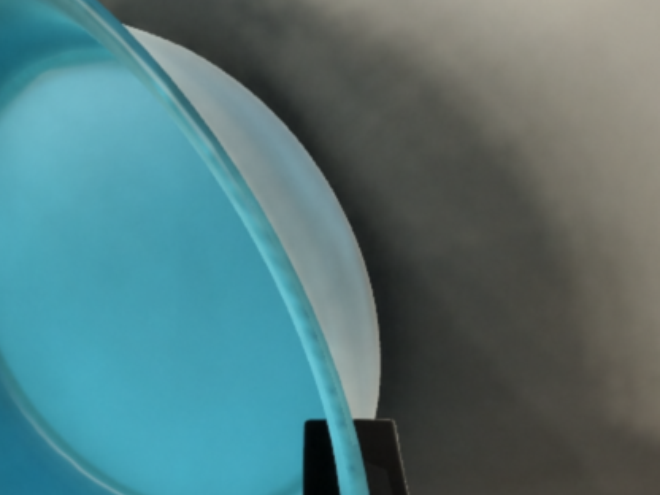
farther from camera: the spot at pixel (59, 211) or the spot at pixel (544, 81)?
the spot at pixel (59, 211)
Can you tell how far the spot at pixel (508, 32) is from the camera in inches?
~5.6 in
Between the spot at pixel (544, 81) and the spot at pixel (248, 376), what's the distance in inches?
~3.6 in
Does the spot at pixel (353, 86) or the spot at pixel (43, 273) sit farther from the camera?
the spot at pixel (43, 273)
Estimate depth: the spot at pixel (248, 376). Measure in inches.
~7.4 in
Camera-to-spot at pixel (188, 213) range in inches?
~7.1 in
